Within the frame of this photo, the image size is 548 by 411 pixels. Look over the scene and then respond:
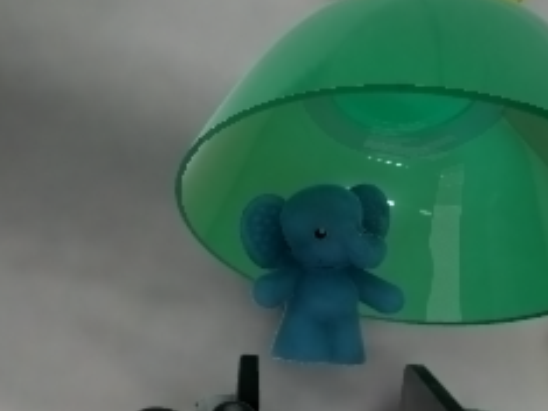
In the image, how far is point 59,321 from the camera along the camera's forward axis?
20.6 centimetres

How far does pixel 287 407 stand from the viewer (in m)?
0.222

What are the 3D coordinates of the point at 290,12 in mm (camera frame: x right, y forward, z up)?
(4, 247, 96)

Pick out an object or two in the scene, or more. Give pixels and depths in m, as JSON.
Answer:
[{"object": "green bowl", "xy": [544, 201], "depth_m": 0.185}, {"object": "blue elephant toy", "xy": [322, 304], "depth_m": 0.194}]

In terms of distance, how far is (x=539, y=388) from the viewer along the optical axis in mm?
250

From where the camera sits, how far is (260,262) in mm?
206

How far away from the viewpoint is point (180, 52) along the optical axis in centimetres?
23.4

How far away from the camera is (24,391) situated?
199mm

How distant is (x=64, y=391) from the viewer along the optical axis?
0.203 meters

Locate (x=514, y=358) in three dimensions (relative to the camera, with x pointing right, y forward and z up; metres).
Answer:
(0.133, 0.249, -0.091)

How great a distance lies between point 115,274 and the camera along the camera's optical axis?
21.4cm
